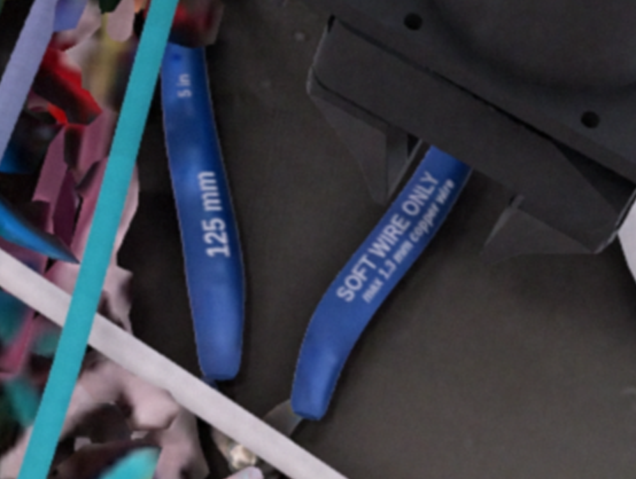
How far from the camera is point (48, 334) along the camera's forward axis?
691 mm

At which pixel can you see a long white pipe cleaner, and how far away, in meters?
[209,407], 0.676 meters

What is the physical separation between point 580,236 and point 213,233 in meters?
0.12

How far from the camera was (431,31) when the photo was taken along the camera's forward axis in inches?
23.15

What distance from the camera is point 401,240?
0.71m

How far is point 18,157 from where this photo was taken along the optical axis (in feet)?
2.29

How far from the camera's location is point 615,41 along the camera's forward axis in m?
0.57

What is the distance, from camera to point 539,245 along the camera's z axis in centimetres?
63.3

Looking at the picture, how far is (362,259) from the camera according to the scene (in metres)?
0.70

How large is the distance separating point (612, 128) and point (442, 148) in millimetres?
39

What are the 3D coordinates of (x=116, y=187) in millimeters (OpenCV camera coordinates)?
(-45, -12, 667)

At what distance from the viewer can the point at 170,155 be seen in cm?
71.2

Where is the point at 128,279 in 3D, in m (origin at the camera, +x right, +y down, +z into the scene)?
(-0.044, 0.009, 0.695)

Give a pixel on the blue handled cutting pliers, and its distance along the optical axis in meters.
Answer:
[206,288], 0.697 meters

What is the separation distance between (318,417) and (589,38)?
154 mm

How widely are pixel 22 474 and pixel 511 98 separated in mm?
139
